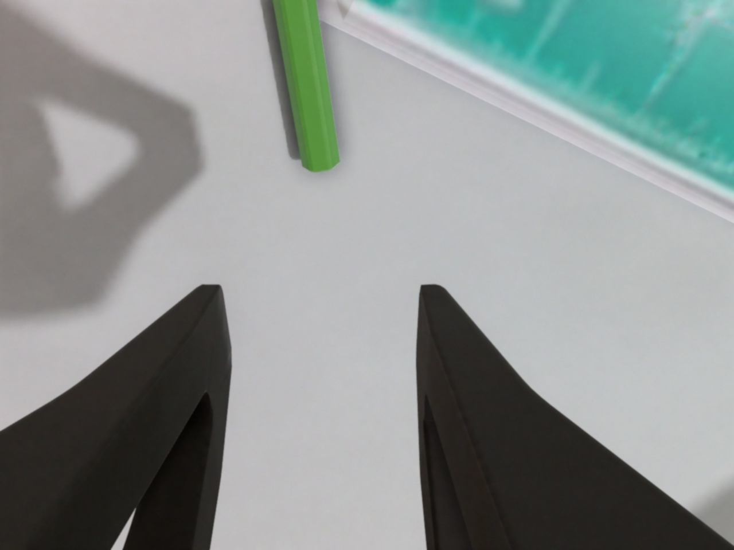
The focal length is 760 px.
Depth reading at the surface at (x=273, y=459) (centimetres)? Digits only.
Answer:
20.6
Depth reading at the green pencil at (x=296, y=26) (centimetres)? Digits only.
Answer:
13.9
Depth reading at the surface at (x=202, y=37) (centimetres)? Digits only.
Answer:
14.6
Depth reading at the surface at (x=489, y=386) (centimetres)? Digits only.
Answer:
7.0
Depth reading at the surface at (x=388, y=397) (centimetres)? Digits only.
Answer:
19.6
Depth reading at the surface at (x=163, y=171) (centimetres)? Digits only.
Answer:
16.0
